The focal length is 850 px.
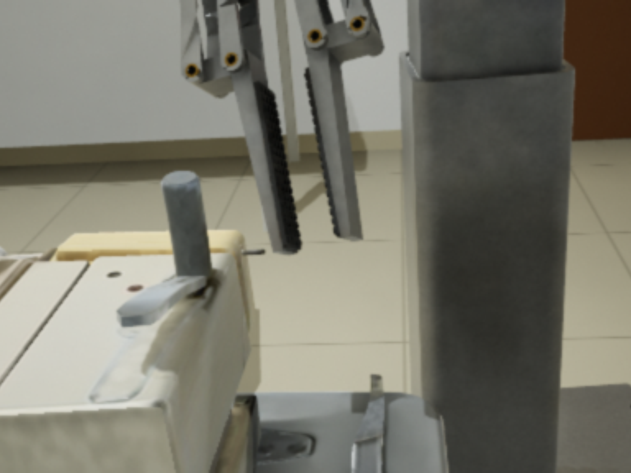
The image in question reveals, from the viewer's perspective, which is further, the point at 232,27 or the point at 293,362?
the point at 293,362

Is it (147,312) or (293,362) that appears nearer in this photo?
(147,312)

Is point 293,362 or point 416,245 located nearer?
point 416,245

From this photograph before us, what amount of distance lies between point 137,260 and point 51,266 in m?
0.026

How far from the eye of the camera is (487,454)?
0.870m

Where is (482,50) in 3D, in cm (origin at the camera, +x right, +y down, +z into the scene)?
(14.1, -15.7, 71.5)

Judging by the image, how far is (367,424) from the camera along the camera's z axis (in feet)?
1.120

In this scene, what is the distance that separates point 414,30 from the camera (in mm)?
756

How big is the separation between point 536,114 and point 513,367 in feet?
0.833

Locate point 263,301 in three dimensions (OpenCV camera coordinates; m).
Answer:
(-0.140, 0.175, 2.297)

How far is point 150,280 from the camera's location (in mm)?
240

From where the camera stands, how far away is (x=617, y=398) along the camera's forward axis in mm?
1222

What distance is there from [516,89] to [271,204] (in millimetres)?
425

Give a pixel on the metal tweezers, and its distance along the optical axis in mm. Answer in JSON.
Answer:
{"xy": [363, 455], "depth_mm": 322}

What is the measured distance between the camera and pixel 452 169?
0.747 metres

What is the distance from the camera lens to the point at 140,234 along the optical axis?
27.5cm

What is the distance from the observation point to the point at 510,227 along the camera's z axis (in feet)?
2.525

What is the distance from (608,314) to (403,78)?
1.481 metres
